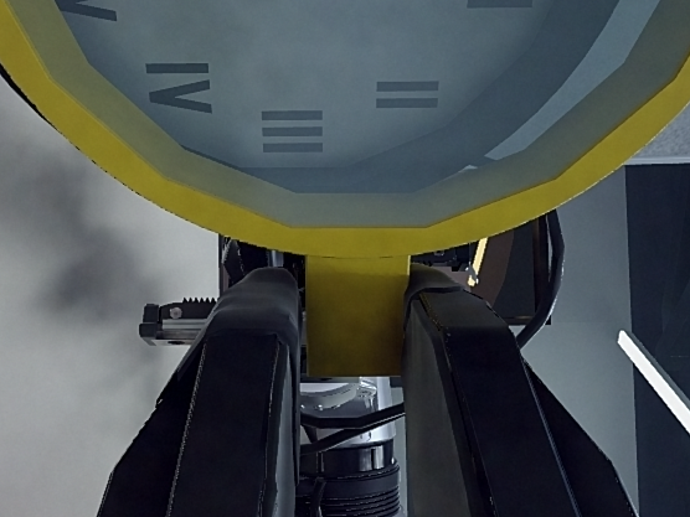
Operator: camera to the surface at <37, 212> longer than camera to the surface at <361, 305>?
Robot: Yes
Operator: does the surface at <106, 432> exceed 61 cm in distance from the camera
Robot: No
Operator: What depth does the camera see the surface at <676, 110> at? A rough figure will do.
Robot: 8 cm
Operator: What is the depth value of the surface at <374, 372>? A rough figure will do.
Robot: 9 cm
Operator: Tell me the distance from the camera to the surface at <4, 327>. A rough figure will do.
Robot: 20 cm
Operator: Say how far the surface at <106, 432> is from the surface at <374, 372>. A rough figure will do.
Robot: 24 cm
